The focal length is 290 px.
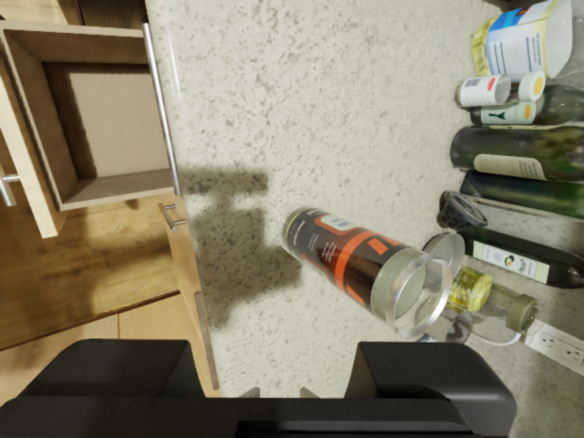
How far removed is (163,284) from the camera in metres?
1.234

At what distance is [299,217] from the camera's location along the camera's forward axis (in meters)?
0.359

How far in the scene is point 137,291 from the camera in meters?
1.187

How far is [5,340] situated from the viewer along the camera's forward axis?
1.005m

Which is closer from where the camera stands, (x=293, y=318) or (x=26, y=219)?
(x=293, y=318)

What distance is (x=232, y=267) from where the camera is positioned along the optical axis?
0.388 metres

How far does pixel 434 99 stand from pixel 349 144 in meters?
0.195

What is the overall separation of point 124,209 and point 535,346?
1.263 m

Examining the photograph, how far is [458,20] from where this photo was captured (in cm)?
47.4

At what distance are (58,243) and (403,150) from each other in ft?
3.736

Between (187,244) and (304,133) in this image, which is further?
(187,244)

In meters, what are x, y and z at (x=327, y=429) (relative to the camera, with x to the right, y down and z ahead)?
(0.004, 0.025, 0.035)

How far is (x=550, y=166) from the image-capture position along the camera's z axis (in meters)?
0.428

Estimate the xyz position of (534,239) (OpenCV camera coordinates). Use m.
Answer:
(0.480, 0.041, 0.577)

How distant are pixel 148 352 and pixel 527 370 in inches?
34.04

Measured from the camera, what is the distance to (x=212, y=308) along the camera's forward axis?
393 mm

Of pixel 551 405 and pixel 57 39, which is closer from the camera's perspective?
pixel 57 39
